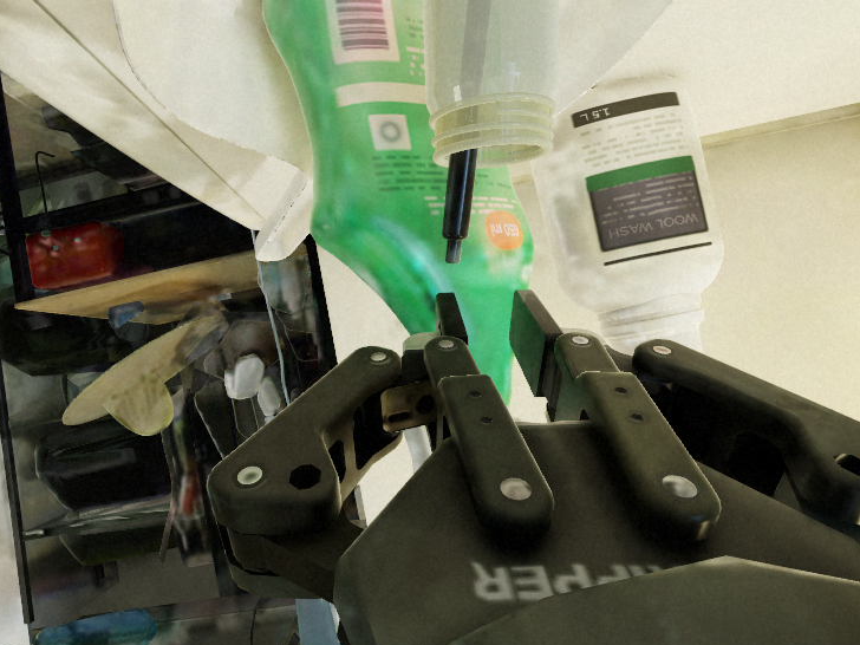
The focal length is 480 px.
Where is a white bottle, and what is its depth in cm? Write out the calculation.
Location: (598, 212)
Edge pixels: (600, 86), (648, 301)
Apparent size = √((648 − 600)² + (301 − 86)²) = 220 px
Actual size ≈ 16.4 cm
Depth = focal length × actual size ÷ apparent size = 480 × 16.4 ÷ 220 = 35.8 cm
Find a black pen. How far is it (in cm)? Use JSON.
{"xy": [460, 232], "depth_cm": 18.4}
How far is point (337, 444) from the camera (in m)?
0.110
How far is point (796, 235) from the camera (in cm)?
60.4
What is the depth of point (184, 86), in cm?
20.5
